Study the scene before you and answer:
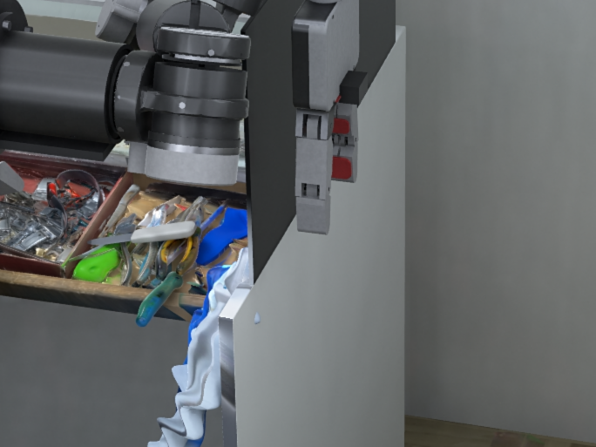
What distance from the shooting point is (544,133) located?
3.987 m

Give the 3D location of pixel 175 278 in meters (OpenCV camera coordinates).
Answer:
(-0.152, 0.068, 3.111)

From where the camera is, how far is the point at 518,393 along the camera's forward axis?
13.926 ft

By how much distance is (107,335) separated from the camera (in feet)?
13.075

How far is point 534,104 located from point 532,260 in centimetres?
28.9

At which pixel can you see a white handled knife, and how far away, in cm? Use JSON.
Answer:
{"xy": [150, 236], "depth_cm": 315.6}

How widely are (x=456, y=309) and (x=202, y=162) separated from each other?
176.2 centimetres

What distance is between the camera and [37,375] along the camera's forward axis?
13.338 feet

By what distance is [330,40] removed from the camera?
276.9cm

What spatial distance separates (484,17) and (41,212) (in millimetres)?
970

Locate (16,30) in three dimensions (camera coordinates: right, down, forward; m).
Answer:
(-0.289, -0.198, 2.580)

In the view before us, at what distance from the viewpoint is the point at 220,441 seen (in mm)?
4025

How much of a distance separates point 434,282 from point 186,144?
1.745 metres

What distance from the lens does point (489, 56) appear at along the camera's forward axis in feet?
12.950

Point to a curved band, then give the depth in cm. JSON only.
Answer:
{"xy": [59, 182], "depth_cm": 329.2}

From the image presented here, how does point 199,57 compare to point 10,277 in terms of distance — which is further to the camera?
point 10,277

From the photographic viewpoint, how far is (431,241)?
4146mm

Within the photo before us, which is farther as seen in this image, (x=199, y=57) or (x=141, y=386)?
(x=141, y=386)

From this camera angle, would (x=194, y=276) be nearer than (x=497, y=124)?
Yes
